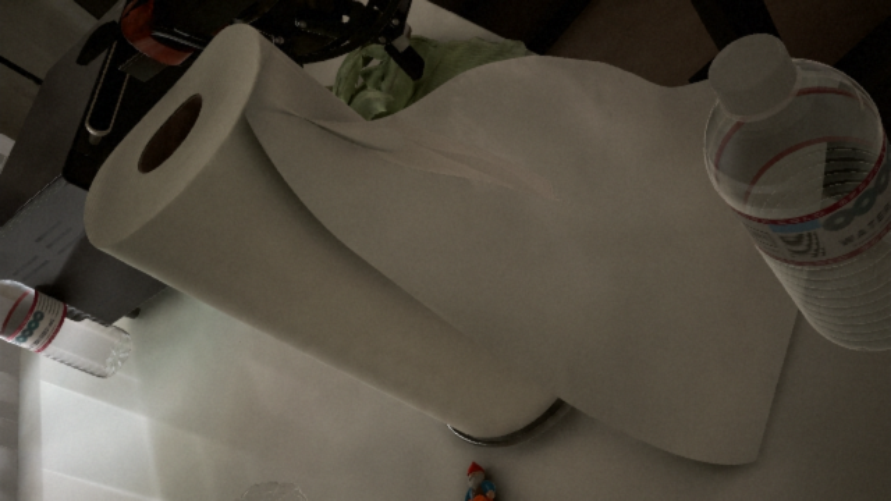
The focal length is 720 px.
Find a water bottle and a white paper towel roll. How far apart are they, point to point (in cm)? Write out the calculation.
Water bottle: at (64, 344), depth ≈ 83.8 cm
White paper towel roll: at (519, 183), depth ≈ 38.2 cm
Offset in the image plane ≈ 50.1 cm
Depth offset = 83.8 - 38.2 = 45.6 cm
Total distance = √(offset in the image plane² + depth offset²) = √(50.1² + 45.6²) = 67.7 cm
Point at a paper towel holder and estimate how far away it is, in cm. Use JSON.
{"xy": [558, 412], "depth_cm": 45.2}
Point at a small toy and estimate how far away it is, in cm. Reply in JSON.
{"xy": [476, 484], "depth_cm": 46.9}
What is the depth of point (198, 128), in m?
0.316
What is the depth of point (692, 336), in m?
0.403
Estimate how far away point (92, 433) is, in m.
0.857
